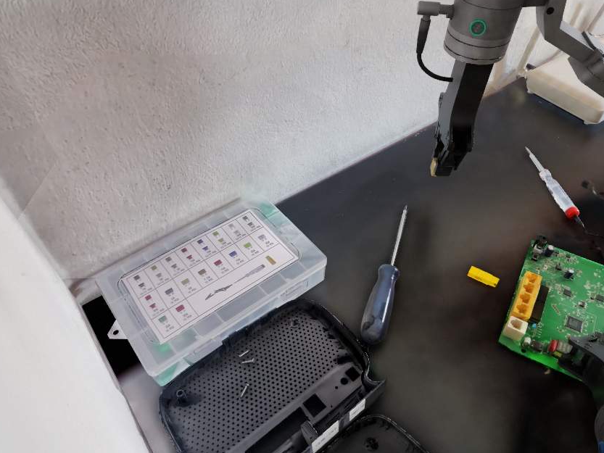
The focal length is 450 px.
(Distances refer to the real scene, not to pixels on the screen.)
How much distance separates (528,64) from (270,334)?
2.009ft

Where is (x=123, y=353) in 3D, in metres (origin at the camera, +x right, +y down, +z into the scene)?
(-0.169, 0.121, 0.435)

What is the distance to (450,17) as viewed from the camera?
0.404 meters

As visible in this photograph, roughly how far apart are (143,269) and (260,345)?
0.454 feet

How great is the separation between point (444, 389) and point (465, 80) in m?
0.287

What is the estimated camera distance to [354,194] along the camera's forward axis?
570mm

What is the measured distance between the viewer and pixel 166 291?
436 mm

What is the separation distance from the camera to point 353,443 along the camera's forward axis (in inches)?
14.66

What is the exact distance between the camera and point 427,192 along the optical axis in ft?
1.869

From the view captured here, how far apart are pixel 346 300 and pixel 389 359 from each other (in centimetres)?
7.5

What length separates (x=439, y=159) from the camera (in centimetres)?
51.4

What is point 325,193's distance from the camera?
1.877 ft

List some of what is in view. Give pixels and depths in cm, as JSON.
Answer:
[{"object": "clear organizer box", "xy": [213, 264], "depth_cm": 45.6}, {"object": "blue handled screwdriver", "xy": [379, 324], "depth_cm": 42.2}, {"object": "black perforated router case", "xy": [205, 393], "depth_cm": 40.2}, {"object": "clear tester screwdriver", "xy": [564, 202], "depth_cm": 53.9}]

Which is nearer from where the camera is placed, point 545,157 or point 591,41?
point 591,41

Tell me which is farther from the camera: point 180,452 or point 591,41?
point 591,41

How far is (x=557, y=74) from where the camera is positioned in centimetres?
67.8

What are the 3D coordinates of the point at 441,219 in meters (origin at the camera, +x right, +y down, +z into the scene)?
(0.166, -0.008, 0.539)

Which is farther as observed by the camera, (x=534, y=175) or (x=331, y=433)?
(x=534, y=175)
